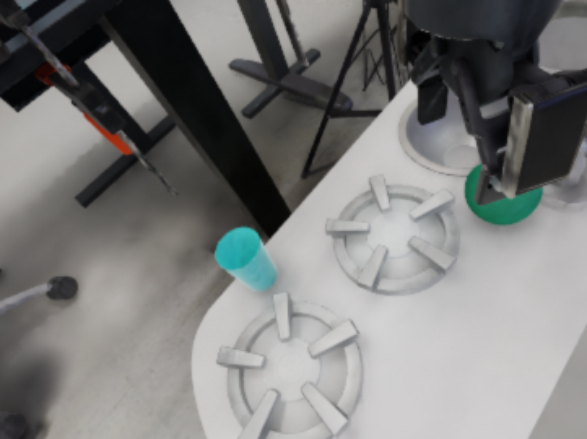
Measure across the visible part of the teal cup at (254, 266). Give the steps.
Physical size ≈ 7.5 cm
Endpoints: (224, 235), (272, 284)
Apparent size = √((272 − 224)² + (284 − 235)²) = 69 px
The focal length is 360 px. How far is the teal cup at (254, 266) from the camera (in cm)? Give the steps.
Distance = focal length × physical size / apparent size = 360 × 7.5 / 69 = 39.1 cm
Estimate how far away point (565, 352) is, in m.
0.293
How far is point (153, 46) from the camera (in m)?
0.463
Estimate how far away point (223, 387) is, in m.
0.356
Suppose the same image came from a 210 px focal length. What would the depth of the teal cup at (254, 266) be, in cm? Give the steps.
Distance = focal length × physical size / apparent size = 210 × 7.5 / 69 = 22.8 cm
